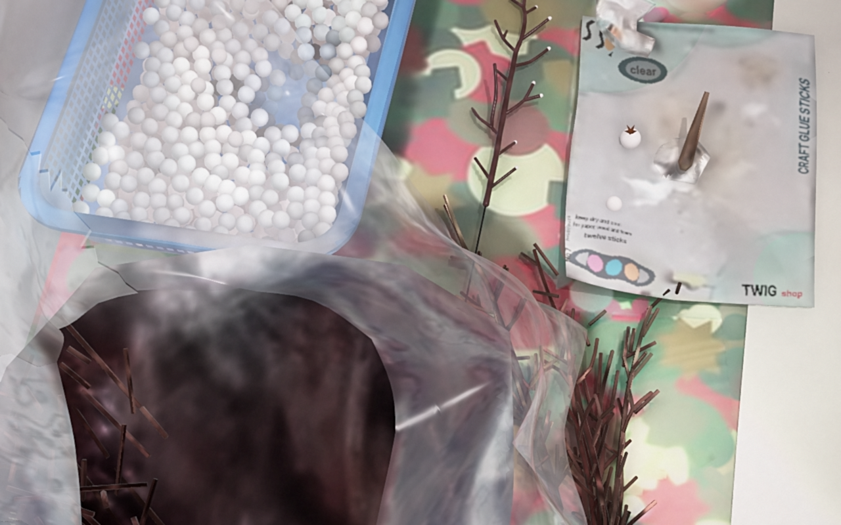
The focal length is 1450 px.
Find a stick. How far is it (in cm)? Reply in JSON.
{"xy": [686, 155], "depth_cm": 85.7}
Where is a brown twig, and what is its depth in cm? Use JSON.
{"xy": [500, 126], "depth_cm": 89.2}
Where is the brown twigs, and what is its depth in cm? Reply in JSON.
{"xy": [601, 490], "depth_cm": 76.8}
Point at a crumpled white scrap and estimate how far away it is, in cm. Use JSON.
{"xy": [621, 23], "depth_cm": 92.2}
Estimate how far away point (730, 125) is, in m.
0.89
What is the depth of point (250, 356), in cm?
68.5
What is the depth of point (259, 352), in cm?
68.5
